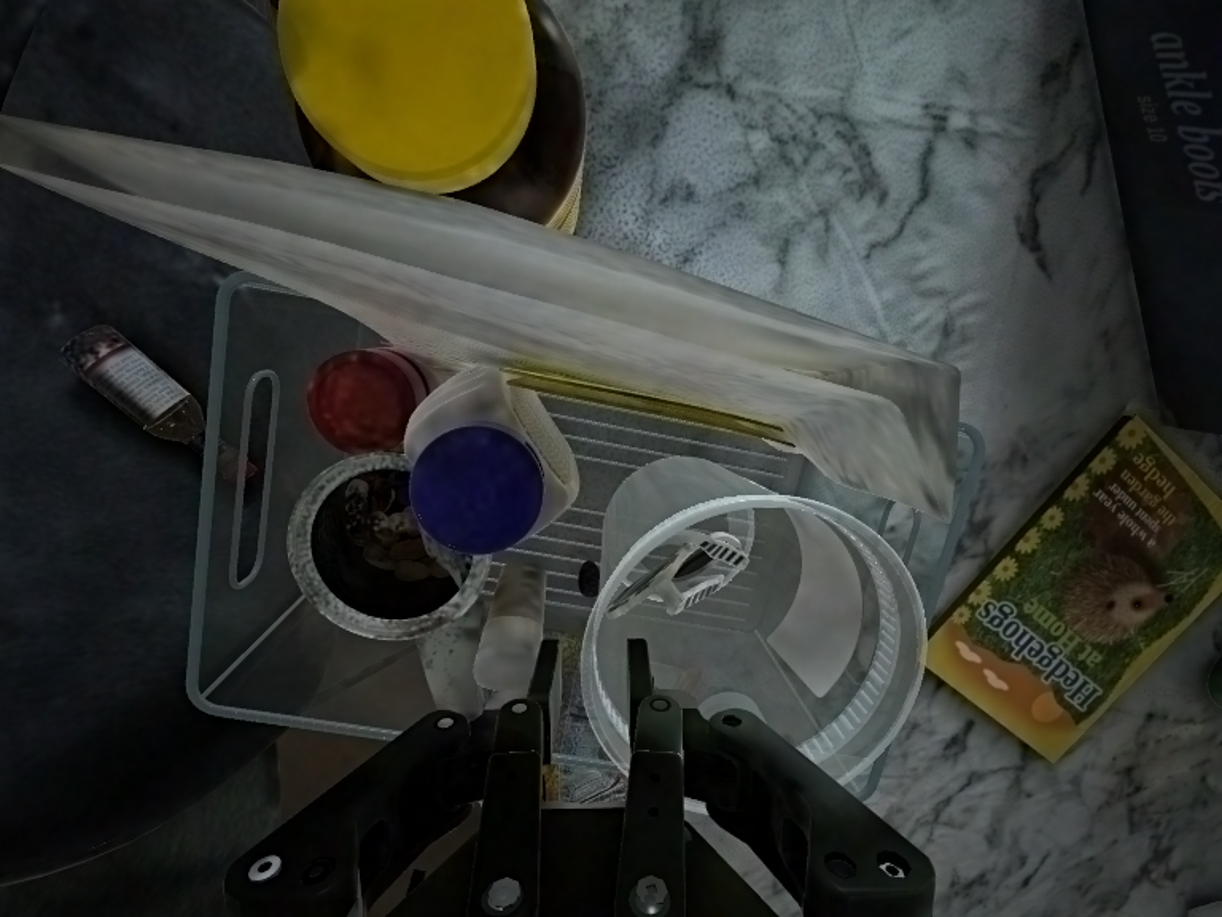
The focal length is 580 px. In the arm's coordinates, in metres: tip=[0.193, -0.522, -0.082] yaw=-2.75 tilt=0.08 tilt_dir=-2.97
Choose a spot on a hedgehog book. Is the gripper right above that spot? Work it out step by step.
Hedgehog book: pixel (1136, 564)
Spot straight below the gripper: (594, 656)
Gap right in the picture ≈ 0.328 m
Gap up in the picture ≈ -0.023 m, after correcting for the viewing angle (in raw pixels, the point is above the landing spot)
Picture right, in the arm's axes = (cos(yaw), sin(yaw)) = (cos(-2.75), sin(-2.75)) = (-0.924, -0.382)
Picture up, in the arm's axes = (-sin(yaw), cos(yaw)) = (0.382, -0.924)
Move = gap right × picture right + gap up × picture up = 0.328 × (-0.924, -0.382) + (-0.023) × (0.382, -0.924) = (-0.312, -0.104) m
New position = tip + move = (0.193, -0.522) + (-0.312, -0.104) = (-0.119, -0.626) m
Length of the move = √((-0.312)² + (-0.104)²) = 0.329 m
Lined up (within 0.02 m)? 0.329 ≥ 0.02, so no
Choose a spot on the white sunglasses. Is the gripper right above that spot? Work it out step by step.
White sunglasses: pixel (662, 578)
Spot straight below the gripper: (594, 656)
Gap right in the picture ≈ 0.026 m
Gap up in the picture ≈ 0.022 m
Picture right, in the arm's axes = (cos(yaw), sin(yaw)) = (cos(-2.75), sin(-2.75)) = (-0.924, -0.382)
Picture up, in the arm's axes = (-sin(yaw), cos(yaw)) = (0.382, -0.924)
Move = gap right × picture right + gap up × picture up = 0.026 × (-0.924, -0.382) + 0.022 × (0.382, -0.924) = (-0.016, -0.030) m
New position = tip + move = (0.193, -0.522) + (-0.016, -0.030) = (0.177, -0.552) m
Length of the move = √((-0.016)² + (-0.030)²) = 0.034 m
Lined up (within 0.02 m)? 0.034 ≥ 0.02, so no
